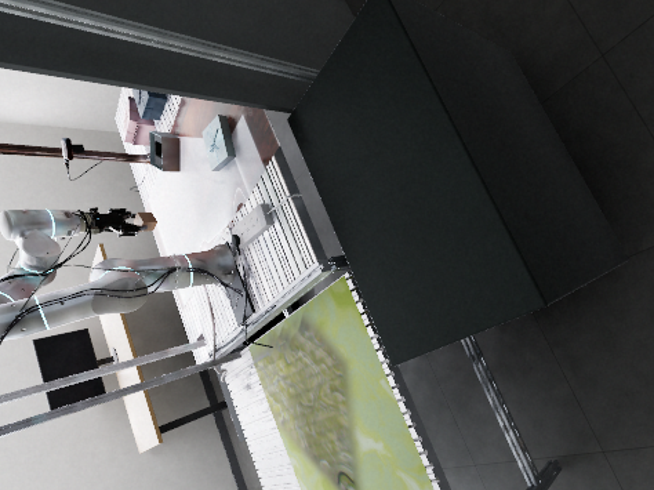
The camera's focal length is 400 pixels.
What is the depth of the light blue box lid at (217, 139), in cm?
136.2
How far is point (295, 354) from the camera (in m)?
1.52
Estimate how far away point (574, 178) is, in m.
1.26
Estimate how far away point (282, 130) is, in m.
2.44
